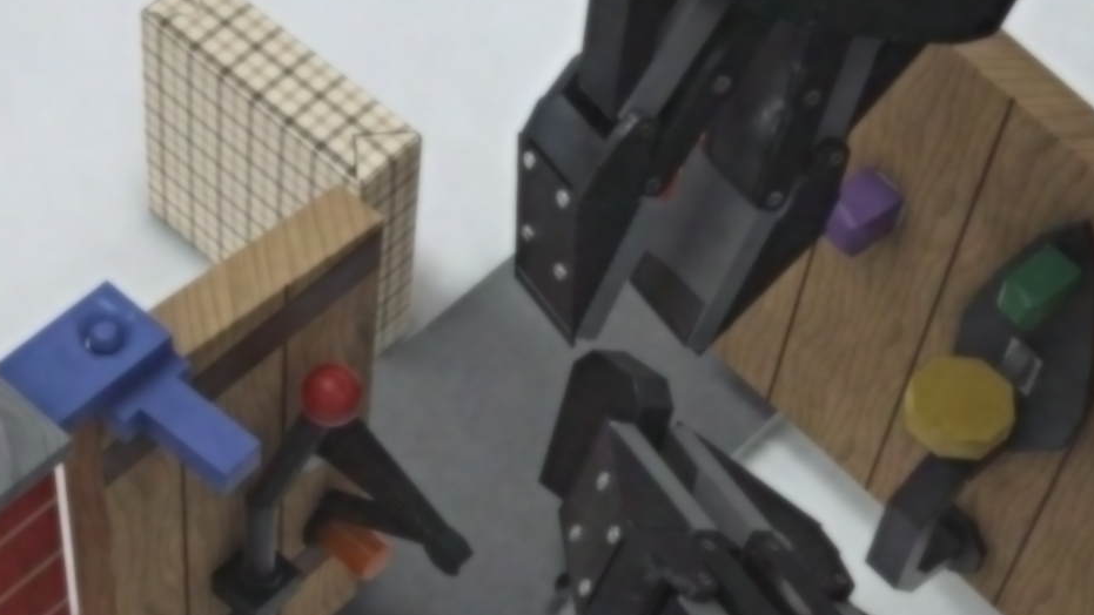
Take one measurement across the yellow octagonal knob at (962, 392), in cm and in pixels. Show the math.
True span: about 2.9 cm
Edges: (913, 376), (1013, 410)
Apparent span = sqrt((1013 - 913)^2 + (410 - 376)^2) = 106 px
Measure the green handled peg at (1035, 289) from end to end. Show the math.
True span: about 2.2 cm
Edges: (1004, 314), (1071, 263)
Apparent span = sqrt((1071 - 1004)^2 + (314 - 263)^2) = 84 px
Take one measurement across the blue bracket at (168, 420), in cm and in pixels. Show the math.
True span: about 3.3 cm
Edges: (134, 382), (231, 490)
Apparent span = sqrt((231 - 134)^2 + (490 - 382)^2) = 145 px
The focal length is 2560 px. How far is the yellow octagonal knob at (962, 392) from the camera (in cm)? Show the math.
Depth = focal length * true span / apparent span = 2560 * 2.9 / 106 = 70.0 cm
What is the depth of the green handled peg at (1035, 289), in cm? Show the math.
Depth = focal length * true span / apparent span = 2560 * 2.2 / 84 = 67.0 cm
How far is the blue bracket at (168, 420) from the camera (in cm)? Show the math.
Depth = focal length * true span / apparent span = 2560 * 3.3 / 145 = 58.3 cm
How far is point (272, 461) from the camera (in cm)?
65.7
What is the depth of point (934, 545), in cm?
79.2
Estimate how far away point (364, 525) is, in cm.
70.7
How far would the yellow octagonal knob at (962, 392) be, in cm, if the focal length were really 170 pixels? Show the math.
Depth = focal length * true span / apparent span = 170 * 2.9 / 106 = 4.7 cm
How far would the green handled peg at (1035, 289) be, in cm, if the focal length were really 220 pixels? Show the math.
Depth = focal length * true span / apparent span = 220 * 2.2 / 84 = 5.8 cm
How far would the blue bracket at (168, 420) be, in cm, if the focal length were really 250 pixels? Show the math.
Depth = focal length * true span / apparent span = 250 * 3.3 / 145 = 5.7 cm
